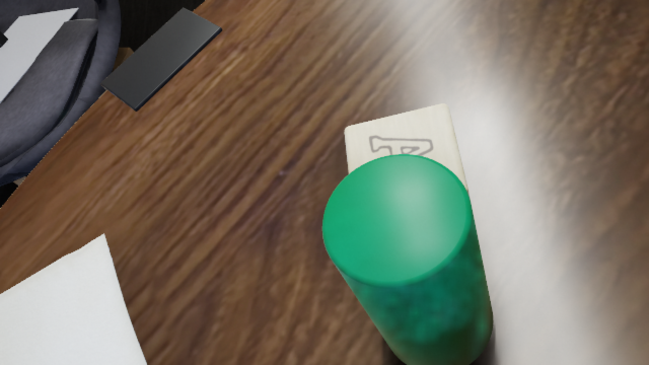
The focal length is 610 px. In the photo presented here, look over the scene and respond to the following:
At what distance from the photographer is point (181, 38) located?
0.853ft

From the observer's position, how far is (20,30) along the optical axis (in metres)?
1.19

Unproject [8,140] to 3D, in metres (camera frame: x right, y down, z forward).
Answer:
(-0.521, -0.069, 1.010)

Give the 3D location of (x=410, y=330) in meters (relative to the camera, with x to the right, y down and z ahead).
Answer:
(0.018, 0.031, 0.129)

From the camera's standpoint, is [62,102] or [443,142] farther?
[62,102]

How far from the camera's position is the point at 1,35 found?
117.5 centimetres

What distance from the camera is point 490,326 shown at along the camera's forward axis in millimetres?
154

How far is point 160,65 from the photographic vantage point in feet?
0.83

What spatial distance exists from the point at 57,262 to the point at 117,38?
0.94m

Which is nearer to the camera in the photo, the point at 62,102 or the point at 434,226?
the point at 434,226

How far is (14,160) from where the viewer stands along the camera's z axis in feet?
3.27

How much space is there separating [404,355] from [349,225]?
0.05 metres

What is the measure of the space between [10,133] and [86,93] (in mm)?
139

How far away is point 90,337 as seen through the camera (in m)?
0.19

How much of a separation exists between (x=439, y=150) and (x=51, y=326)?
0.14 metres

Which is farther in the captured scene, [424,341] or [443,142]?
[443,142]

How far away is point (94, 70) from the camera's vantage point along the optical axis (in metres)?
1.06

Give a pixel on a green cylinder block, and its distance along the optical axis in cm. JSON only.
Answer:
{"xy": [410, 233], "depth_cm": 11.5}
